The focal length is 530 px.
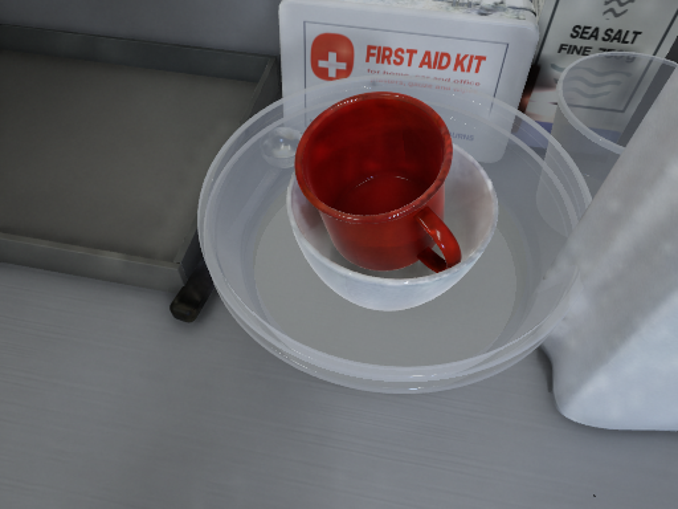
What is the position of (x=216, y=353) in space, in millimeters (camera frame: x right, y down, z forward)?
(-87, 70, 371)

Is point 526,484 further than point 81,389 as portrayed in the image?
No

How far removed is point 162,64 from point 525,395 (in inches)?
18.55

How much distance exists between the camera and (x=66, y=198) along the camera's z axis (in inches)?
17.72

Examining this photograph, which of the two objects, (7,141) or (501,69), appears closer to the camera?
(501,69)

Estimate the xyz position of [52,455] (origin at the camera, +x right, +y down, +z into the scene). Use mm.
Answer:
(-180, 126, 330)

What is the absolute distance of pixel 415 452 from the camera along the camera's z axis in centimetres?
33.2

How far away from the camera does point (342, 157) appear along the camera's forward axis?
0.354m

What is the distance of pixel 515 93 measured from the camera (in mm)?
421

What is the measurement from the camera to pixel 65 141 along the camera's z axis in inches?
19.38

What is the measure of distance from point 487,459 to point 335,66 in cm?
31.7

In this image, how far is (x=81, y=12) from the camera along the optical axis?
1.726 ft

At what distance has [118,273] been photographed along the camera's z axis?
391 mm

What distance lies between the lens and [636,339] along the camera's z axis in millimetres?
262

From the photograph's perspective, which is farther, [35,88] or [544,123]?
[35,88]

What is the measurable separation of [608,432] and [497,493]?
0.087 m

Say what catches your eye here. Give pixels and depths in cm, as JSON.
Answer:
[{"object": "dark utensil", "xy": [187, 310], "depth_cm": 37.4}, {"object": "red cup", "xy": [370, 174], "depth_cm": 38.3}]

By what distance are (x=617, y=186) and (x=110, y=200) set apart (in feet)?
1.255
